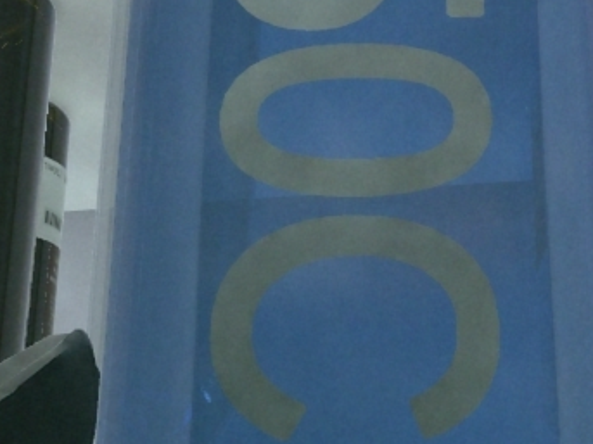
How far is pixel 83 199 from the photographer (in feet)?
2.528

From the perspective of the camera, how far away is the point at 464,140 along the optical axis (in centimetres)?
12.2

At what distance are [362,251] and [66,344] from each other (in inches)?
1.81

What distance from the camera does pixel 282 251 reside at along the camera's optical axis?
120 millimetres

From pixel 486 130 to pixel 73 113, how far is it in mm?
523

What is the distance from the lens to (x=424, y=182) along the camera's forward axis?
0.396ft

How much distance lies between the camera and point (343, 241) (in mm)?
120

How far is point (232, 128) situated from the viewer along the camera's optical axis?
0.410 ft

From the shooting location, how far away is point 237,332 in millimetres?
117

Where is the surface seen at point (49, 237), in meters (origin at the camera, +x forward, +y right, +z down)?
(0.579, -0.132, 0.008)

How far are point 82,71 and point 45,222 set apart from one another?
83mm

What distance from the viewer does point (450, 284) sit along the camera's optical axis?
0.384 ft

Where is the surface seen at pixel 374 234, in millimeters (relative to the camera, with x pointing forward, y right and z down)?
(119, 9, 1)

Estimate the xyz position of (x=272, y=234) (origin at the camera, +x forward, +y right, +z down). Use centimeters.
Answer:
(12.1, -0.3, 0.1)

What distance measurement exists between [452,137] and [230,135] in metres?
0.026

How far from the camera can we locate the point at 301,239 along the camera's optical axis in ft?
0.394

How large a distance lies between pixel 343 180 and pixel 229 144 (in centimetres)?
1.4
